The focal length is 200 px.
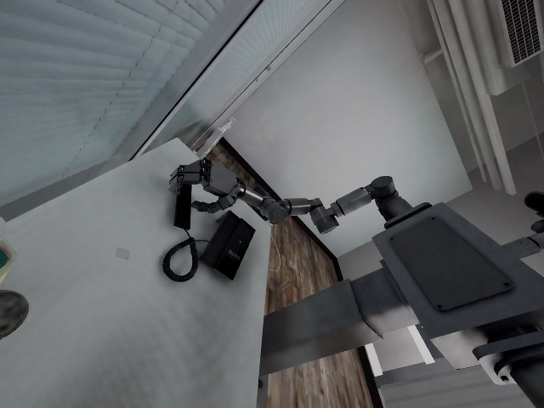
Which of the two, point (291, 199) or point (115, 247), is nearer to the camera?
point (115, 247)

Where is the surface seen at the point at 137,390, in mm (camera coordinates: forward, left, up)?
(331, 223, -309)

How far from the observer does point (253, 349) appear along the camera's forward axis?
1.809 ft

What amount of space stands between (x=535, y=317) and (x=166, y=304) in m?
0.704

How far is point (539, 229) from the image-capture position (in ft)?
1.523

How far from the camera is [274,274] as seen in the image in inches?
87.68

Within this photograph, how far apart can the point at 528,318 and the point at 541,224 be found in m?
0.254

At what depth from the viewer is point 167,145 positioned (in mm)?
754

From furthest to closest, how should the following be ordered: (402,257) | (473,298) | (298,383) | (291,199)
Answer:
1. (298,383)
2. (291,199)
3. (402,257)
4. (473,298)

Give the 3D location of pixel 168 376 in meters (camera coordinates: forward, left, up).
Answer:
(0.373, 0.193, -0.323)

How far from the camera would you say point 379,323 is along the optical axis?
0.550 metres

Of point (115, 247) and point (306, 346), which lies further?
point (306, 346)

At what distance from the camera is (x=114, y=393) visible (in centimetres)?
30.9

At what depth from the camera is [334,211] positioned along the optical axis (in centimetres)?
84.3

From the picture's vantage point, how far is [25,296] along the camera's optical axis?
0.967 ft

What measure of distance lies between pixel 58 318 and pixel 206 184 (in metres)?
0.374

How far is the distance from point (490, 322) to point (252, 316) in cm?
54.0
